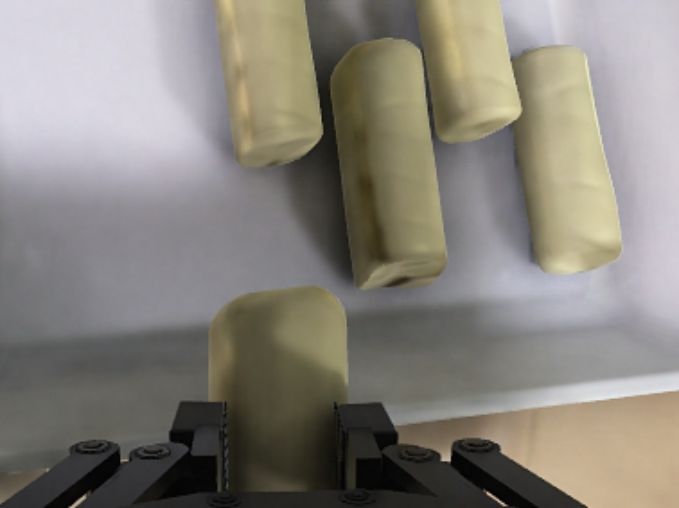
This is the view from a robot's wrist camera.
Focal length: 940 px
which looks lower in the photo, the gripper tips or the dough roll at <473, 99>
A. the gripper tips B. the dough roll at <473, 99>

A

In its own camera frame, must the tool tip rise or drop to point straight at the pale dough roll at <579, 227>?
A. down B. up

B

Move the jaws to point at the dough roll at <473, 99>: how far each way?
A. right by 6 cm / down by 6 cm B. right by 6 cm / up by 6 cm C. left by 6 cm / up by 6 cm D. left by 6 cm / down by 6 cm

B

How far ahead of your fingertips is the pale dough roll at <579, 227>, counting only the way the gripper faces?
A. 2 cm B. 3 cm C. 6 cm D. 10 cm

D

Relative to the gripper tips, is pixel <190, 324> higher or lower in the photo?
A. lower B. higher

B

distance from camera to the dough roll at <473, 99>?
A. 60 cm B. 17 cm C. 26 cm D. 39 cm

C

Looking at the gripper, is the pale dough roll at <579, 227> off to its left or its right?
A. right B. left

A

